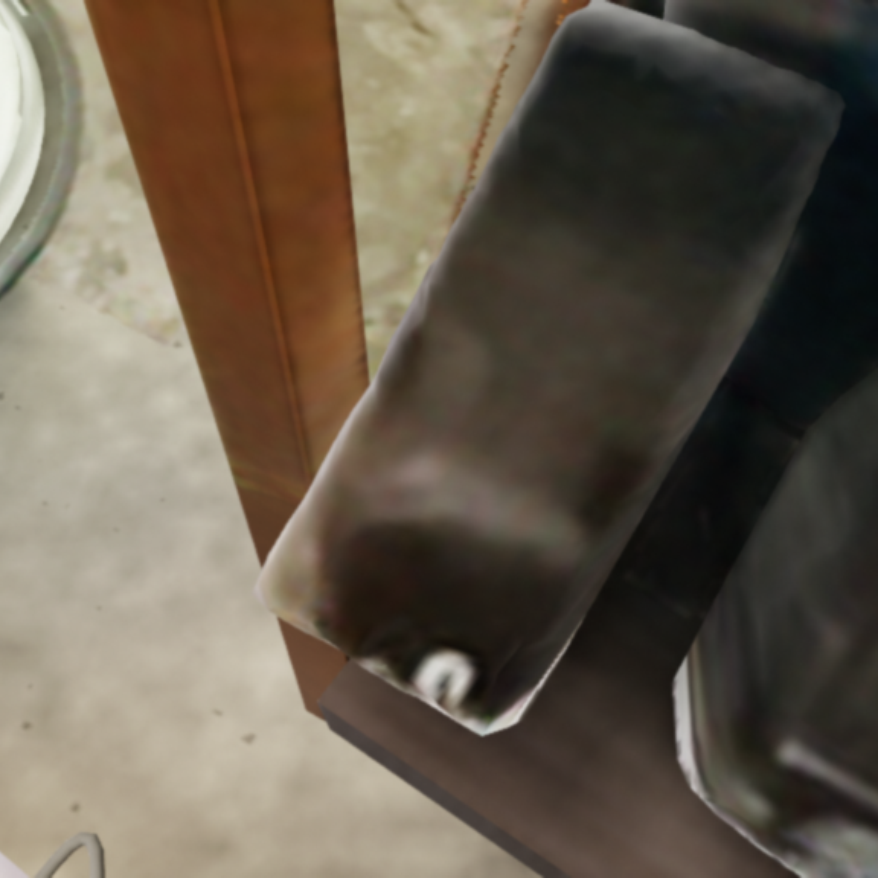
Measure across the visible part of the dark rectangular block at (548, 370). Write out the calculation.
True size ~ 14.6 cm
Opposite edges: (380, 678), (726, 45)
Size in the image = sqrt((726 - 380)**2 + (678 - 45)**2) = 721 px
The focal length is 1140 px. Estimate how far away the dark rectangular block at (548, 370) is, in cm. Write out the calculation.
Distance = focal length * true size / size in the image = 1140 * 14.6 / 721 = 23.1 cm
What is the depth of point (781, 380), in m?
0.359
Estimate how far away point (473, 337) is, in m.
0.229
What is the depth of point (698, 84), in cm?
20.9
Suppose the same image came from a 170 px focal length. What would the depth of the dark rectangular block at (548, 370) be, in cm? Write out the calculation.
Distance = focal length * true size / size in the image = 170 * 14.6 / 721 = 3.4 cm
